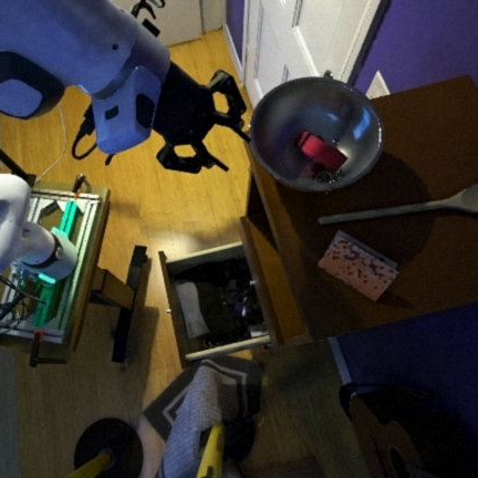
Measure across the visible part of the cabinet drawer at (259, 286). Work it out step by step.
Actual size ≈ 33.9 cm
Endpoints: (240, 223), (277, 346)
Size in the image = √((277 - 240)² + (346 - 223)²) = 128 px
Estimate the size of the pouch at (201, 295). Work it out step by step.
Actual size ≈ 18.0 cm
Endpoints: (197, 275), (210, 330)
Size in the image = √((210 - 197)² + (330 - 275)²) = 57 px
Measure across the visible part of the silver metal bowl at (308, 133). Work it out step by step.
Actual size ≈ 19.6 cm
Endpoints: (249, 133), (384, 133)
Size in the image = 384 - 249 = 135 px
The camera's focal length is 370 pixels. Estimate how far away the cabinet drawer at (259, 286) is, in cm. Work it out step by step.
Depth = focal length · actual size / size in the image = 370 · 33.9 / 128 = 98.0 cm
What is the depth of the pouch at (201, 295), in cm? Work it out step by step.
Depth = focal length · actual size / size in the image = 370 · 18.0 / 57 = 116.8 cm
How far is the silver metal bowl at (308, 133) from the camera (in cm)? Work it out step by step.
Depth = focal length · actual size / size in the image = 370 · 19.6 / 135 = 53.7 cm
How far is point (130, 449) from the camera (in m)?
1.815
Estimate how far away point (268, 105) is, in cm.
60.4
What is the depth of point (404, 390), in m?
1.126
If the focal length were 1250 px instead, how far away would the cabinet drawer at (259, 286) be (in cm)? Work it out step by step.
Depth = focal length · actual size / size in the image = 1250 · 33.9 / 128 = 331.1 cm
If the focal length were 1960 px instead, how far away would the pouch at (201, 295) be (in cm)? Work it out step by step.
Depth = focal length · actual size / size in the image = 1960 · 18.0 / 57 = 618.9 cm
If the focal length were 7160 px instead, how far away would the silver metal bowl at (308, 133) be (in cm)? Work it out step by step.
Depth = focal length · actual size / size in the image = 7160 · 19.6 / 135 = 1039.5 cm
